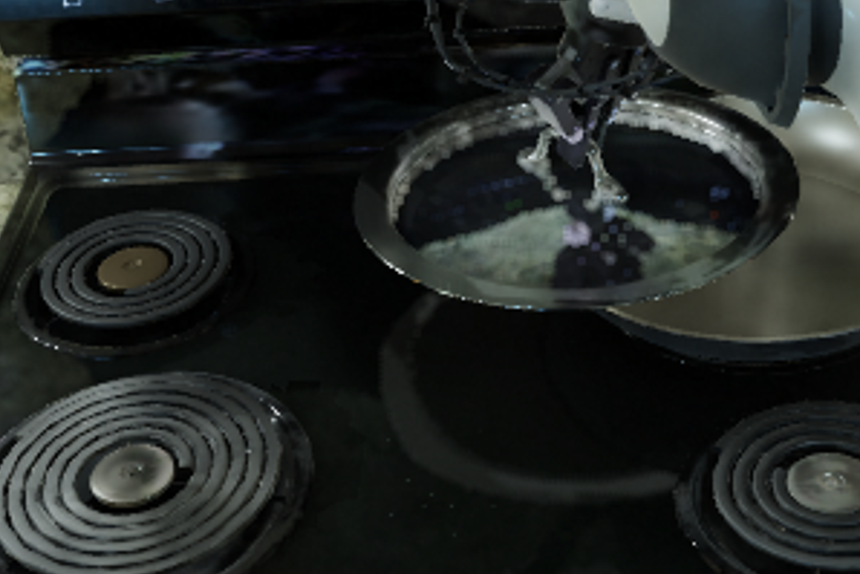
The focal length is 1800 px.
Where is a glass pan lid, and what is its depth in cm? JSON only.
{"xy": [621, 235], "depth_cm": 121.6}
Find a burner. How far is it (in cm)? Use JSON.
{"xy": [50, 436], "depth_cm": 120.4}
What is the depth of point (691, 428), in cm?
116.9
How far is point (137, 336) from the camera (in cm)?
136.0
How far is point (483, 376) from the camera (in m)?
1.237
